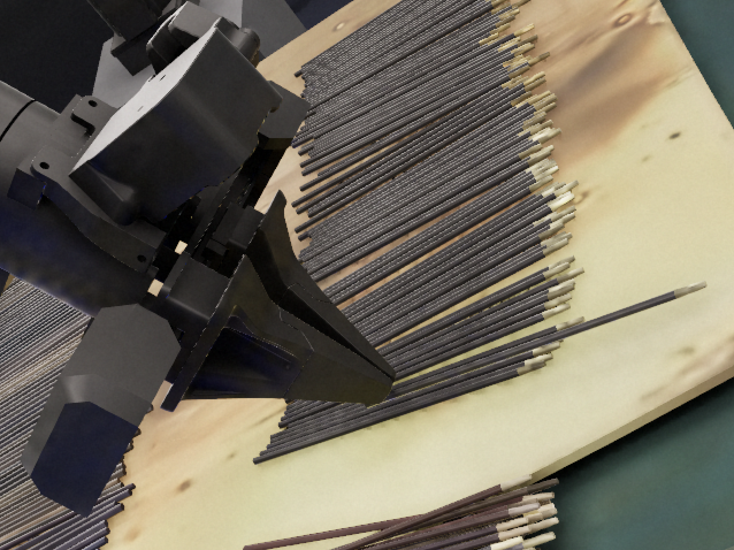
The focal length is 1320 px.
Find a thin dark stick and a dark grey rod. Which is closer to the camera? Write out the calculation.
Thin dark stick: at (398, 392), depth ≈ 47.9 cm
Dark grey rod: at (338, 186), depth ≈ 65.0 cm
Depths: 47.9 < 65.0
Answer: thin dark stick
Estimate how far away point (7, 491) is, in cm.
63.2
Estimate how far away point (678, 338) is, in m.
0.441
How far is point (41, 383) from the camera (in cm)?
68.9
